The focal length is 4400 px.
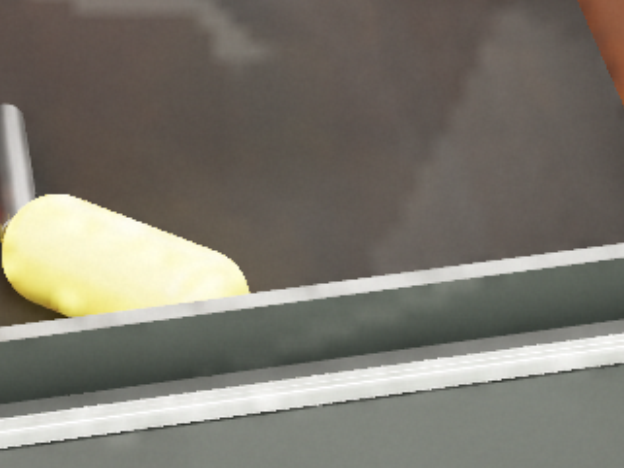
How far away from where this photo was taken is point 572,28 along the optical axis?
0.68m

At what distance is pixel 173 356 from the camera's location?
35.1 centimetres

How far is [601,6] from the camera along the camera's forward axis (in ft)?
2.21

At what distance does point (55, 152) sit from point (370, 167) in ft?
0.16

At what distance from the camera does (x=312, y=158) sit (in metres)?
0.66

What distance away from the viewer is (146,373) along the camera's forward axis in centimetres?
35.2

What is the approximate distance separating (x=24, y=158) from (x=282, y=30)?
6.0 cm

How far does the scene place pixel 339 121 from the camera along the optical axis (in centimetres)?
66.3

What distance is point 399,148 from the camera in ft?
2.15

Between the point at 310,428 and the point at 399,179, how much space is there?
11.76 inches

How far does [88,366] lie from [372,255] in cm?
28.2

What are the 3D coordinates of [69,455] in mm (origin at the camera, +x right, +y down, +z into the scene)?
(-19, 18, 349)

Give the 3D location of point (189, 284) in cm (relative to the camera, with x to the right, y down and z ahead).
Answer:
(-1.7, 0.7, 60.1)

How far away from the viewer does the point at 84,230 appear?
612 millimetres

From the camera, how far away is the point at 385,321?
0.35m

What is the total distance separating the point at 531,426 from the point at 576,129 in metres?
0.31

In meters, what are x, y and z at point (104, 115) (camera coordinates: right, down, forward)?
(-0.032, -0.018, 0.669)

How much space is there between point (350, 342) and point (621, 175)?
29.6 cm
